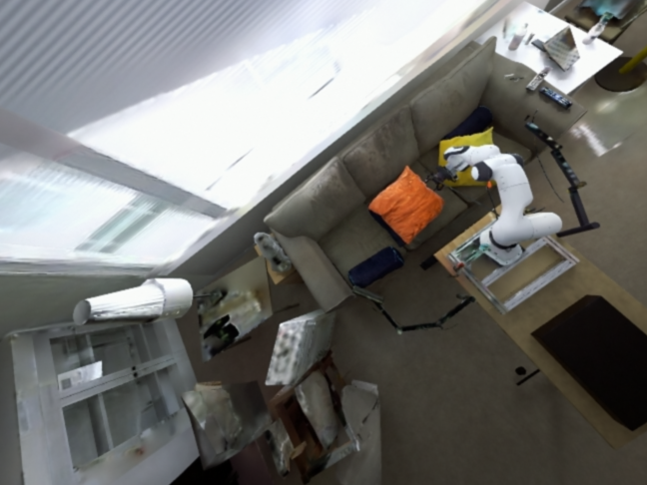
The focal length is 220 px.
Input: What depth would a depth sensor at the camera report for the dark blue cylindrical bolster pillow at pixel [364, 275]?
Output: By my estimate, the dark blue cylindrical bolster pillow at pixel [364, 275] is 1.66 metres from the camera.
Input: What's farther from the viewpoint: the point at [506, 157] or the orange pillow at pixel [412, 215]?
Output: Comparing how far the point at [506, 157] and the orange pillow at pixel [412, 215] are from the camera, the farther is the orange pillow at pixel [412, 215].
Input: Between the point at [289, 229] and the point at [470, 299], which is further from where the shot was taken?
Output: Of the point at [470, 299] and the point at [289, 229], the one sitting further away is the point at [289, 229].
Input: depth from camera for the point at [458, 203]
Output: The range from the camera to the point at [458, 203] is 1.72 metres.
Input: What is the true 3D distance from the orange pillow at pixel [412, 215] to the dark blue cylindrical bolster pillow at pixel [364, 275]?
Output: Between the orange pillow at pixel [412, 215] and the dark blue cylindrical bolster pillow at pixel [364, 275], the distance is 0.55 metres.
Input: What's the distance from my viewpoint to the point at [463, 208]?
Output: Along the camera's viewing axis, the point at [463, 208] is 1.71 metres out.
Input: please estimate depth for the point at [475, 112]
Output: Along the camera's viewing axis, the point at [475, 112] is 1.62 metres out.
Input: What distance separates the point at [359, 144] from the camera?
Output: The image puts the point at [359, 144] at a depth of 1.53 metres.
